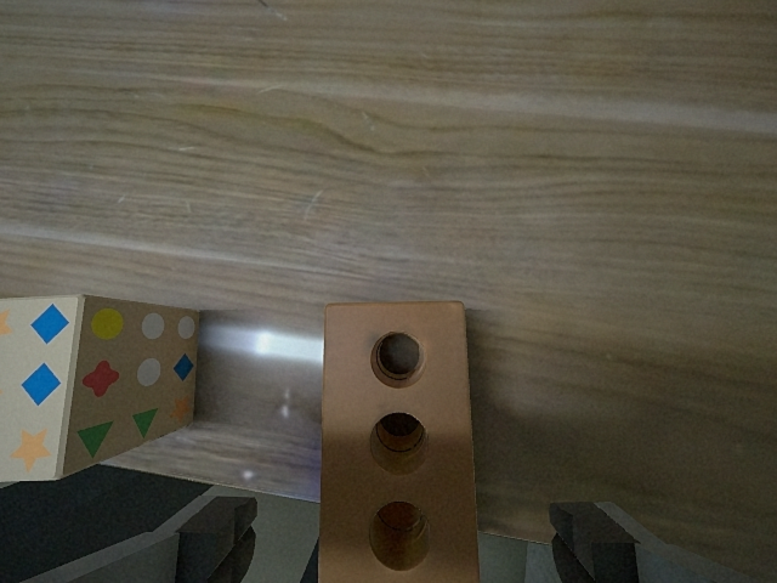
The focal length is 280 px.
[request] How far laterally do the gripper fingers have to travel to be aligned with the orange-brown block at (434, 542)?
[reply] Right by 0.011 m
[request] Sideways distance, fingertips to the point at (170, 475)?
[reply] Left by 0.111 m
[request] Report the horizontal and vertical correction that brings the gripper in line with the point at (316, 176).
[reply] Left by 0.046 m and up by 0.138 m
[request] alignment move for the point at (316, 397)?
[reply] Left by 0.041 m and up by 0.020 m
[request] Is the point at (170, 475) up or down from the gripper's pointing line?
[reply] Down
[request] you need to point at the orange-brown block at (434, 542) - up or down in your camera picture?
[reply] Down
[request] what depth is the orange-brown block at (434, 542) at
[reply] 0.093 m
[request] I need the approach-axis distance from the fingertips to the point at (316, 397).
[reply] 0.058 m
